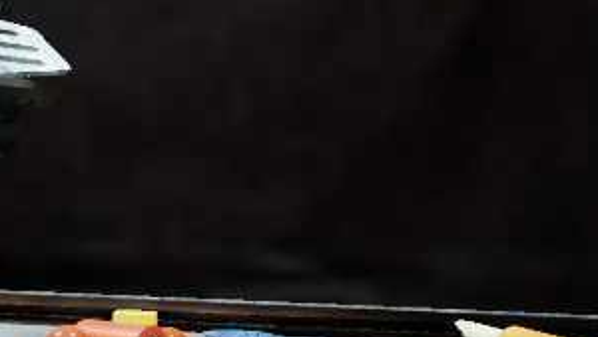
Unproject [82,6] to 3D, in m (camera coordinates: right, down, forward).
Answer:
(-0.134, -0.101, 0.756)

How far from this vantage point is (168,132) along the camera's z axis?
0.752m

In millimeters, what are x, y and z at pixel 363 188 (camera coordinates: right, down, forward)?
(39, 12, 749)

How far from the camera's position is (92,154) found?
0.752 metres

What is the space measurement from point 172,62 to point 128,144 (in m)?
0.057

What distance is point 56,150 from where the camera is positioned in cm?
75.2

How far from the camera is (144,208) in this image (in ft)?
2.460

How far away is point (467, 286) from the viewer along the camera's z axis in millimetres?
747

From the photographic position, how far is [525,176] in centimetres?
74.8

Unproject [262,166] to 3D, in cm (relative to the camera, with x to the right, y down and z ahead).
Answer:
(-2.3, -0.1, 75.0)

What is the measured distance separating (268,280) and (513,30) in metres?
0.210

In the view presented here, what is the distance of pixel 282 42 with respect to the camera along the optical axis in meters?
0.753

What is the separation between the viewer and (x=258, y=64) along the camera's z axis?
75.3 centimetres

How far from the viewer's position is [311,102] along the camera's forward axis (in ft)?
2.465

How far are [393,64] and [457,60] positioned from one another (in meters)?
0.038

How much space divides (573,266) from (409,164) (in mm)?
113

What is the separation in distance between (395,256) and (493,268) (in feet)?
0.190
